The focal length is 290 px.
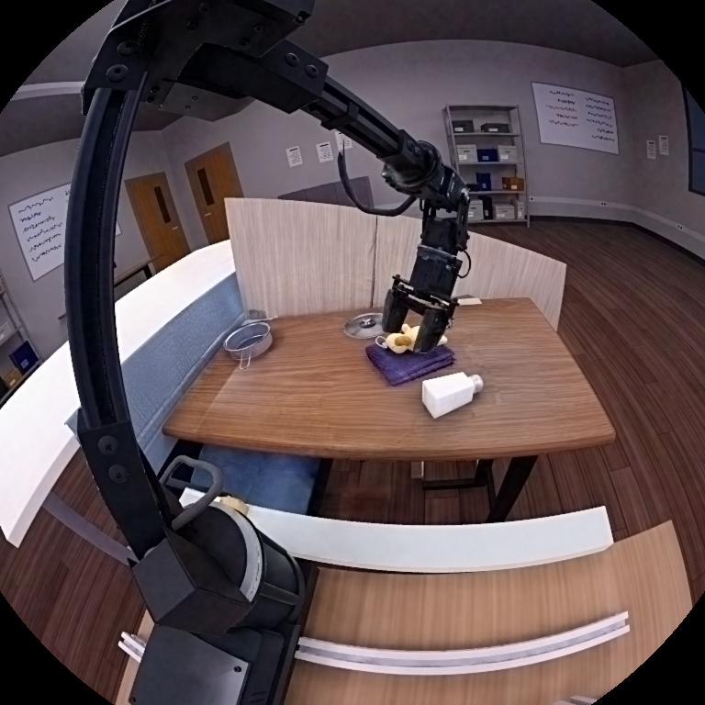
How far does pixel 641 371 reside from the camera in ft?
3.33

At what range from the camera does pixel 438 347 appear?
423mm

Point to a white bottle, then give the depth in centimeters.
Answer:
[441,397], 31.1 centimeters

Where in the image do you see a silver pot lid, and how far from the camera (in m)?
[370, 330], 0.515 m

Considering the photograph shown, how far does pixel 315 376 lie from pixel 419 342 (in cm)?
19.8

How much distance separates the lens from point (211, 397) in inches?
17.59

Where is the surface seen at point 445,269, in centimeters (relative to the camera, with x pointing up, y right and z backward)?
(8.8, 9.9, -29.2)

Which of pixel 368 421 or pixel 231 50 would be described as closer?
pixel 231 50

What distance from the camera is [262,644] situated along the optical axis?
0.358 ft

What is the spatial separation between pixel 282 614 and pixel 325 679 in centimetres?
8.1

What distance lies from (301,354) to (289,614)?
399 millimetres

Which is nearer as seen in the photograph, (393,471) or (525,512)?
(525,512)

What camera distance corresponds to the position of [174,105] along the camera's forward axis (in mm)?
101

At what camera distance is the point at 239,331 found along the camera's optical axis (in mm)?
570

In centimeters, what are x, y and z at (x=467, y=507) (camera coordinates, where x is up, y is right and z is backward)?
(-51.0, 38.0, -82.4)

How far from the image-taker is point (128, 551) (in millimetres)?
526

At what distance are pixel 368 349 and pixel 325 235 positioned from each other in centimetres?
23.7

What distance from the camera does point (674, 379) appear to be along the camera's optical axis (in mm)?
881

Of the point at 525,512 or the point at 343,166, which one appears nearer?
the point at 343,166
